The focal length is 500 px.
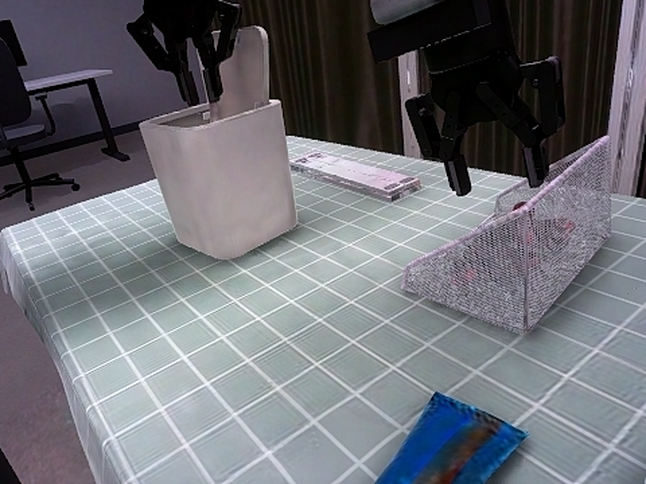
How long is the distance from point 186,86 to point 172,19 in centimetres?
7.2

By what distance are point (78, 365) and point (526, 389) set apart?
0.380m

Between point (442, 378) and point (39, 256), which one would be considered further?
point (39, 256)

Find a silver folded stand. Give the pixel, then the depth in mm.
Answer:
(397, 188), 695 mm

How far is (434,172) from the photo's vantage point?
2.542ft

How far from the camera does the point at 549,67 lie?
15.53 inches

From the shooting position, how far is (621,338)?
38.5 cm

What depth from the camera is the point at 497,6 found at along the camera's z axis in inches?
15.75

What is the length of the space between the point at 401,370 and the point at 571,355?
0.413 feet

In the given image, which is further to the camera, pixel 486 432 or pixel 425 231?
pixel 425 231

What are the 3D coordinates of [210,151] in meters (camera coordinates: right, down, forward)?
(-0.123, -0.099, 0.539)

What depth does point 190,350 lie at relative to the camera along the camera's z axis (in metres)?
0.447

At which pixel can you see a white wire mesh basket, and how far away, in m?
[551, 186], 0.386 m

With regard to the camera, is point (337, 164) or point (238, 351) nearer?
point (238, 351)

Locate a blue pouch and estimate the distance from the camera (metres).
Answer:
[436, 441], 0.296 metres

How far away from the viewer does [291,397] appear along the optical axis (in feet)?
1.233

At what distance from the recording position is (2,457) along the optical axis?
68.3 centimetres

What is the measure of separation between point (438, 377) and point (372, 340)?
0.226 feet

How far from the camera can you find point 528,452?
0.306m

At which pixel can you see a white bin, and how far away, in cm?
[211,174], 55.0 cm

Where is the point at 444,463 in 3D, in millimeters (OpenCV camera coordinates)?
(68, 124, 280)
